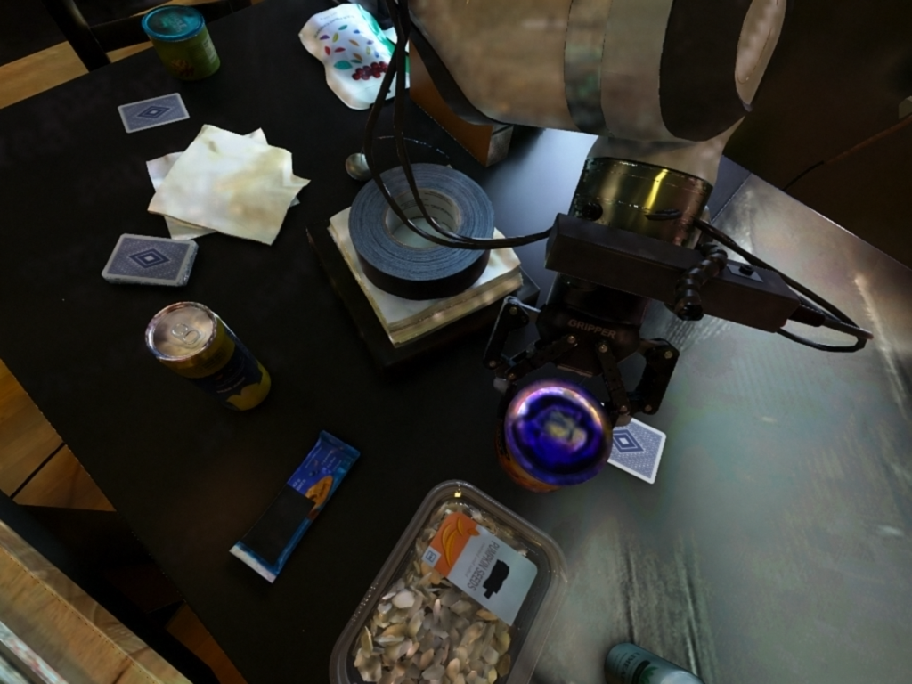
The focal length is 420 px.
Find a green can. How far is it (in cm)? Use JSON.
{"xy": [195, 62], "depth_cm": 64.9}
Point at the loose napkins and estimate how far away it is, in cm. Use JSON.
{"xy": [230, 175], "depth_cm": 57.4}
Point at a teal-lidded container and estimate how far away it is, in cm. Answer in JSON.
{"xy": [176, 24], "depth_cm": 62.5}
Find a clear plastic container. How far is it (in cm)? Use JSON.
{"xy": [530, 668], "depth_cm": 32.8}
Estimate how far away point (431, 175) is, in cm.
46.5
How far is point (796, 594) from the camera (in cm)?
43.0
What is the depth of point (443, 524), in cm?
36.6
